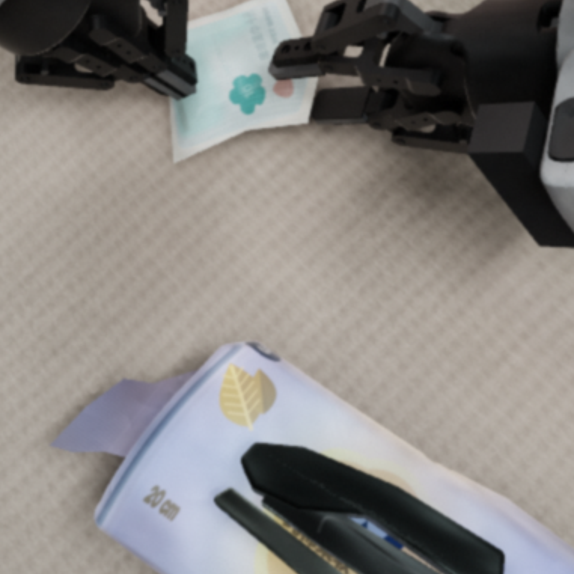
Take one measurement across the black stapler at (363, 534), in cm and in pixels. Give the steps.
Actual span: about 3.9 cm
Edge pixels: (344, 564), (396, 486)
Span in the image = sqrt((396 - 344)^2 + (564 - 486)^2) = 94 px
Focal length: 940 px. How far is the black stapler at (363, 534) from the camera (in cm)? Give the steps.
Distance = focal length * actual span / span in the image = 940 * 3.9 / 94 = 39.0 cm
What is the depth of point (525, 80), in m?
0.432
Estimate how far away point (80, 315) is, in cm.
54.7
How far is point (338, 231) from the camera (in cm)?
55.5
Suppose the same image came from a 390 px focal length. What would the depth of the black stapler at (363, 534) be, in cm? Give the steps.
Distance = focal length * actual span / span in the image = 390 * 3.9 / 94 = 16.2 cm
